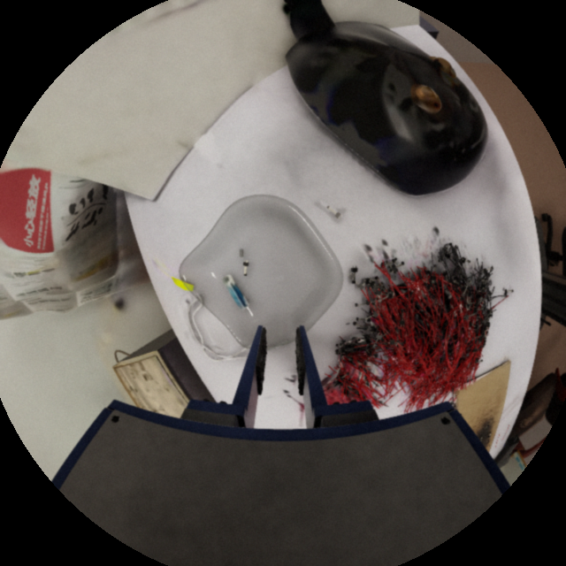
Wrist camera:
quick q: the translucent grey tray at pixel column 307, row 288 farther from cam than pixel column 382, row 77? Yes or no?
yes
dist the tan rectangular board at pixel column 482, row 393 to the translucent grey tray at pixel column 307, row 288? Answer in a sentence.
They're about 34.5 centimetres apart.
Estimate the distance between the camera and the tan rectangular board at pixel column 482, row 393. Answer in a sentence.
It's 19.6 centimetres away.
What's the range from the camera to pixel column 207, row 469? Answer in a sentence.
The camera is 4.4 centimetres from pixel column 207, row 469.
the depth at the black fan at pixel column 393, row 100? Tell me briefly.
11.6 centimetres.
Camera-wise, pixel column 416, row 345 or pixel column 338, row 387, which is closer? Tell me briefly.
Should be pixel column 416, row 345.
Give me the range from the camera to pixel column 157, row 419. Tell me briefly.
About 6.0 centimetres.
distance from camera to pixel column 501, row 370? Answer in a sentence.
It's 17.9 centimetres away.
